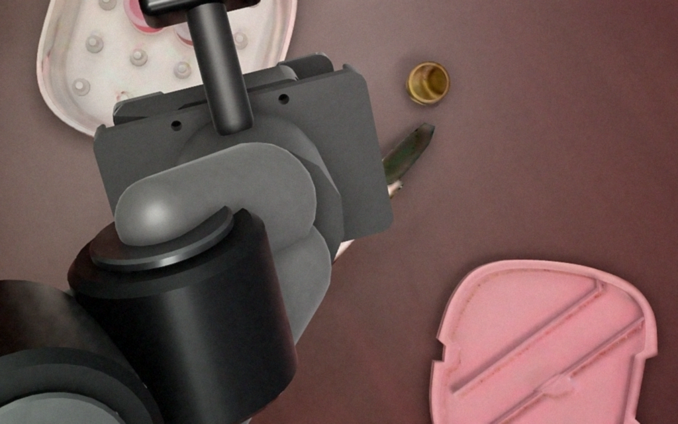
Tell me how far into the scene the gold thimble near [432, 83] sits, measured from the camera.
The gold thimble near [432, 83] has a depth from the camera of 61.4 cm.
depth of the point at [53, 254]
Measured from the camera, the point at [53, 254] is 59.7 cm away.
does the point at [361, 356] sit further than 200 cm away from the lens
no
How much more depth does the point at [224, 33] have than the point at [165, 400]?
The front-to-back separation from the point at [165, 400] back to the point at [224, 33] is 7.5 cm.
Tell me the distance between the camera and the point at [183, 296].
The photo places the point at [183, 296] at a depth of 31.3 cm.
